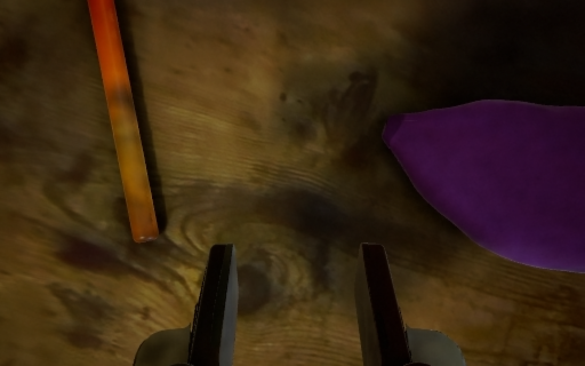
the red-orange marker seen at (126, 132) depth (from camera) = 0.22 m
distance from camera to the spot at (459, 220) = 0.23 m
the spot at (69, 151) → the red-orange marker seen at (126, 132) length = 0.03 m
farther from lens, the spot at (536, 183) or the spot at (384, 313) = The spot at (536, 183)
measured distance the spot at (296, 267) to the spot at (35, 232) = 0.13 m
depth at the spot at (69, 151) = 0.23 m
lens-to-spot at (89, 326) distance = 0.22 m
depth of the spot at (35, 232) = 0.22 m
